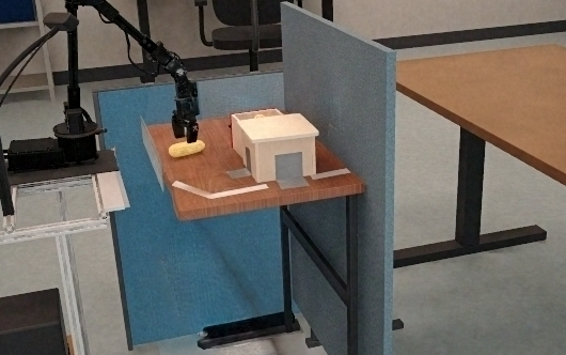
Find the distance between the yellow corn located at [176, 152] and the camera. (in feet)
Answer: 5.9
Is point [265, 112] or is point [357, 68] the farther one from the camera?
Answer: point [265, 112]
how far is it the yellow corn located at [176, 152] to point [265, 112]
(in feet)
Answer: 0.8
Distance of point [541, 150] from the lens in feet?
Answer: 5.7
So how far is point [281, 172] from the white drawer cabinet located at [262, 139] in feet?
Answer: 0.3
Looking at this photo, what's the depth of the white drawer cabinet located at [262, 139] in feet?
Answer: 5.3
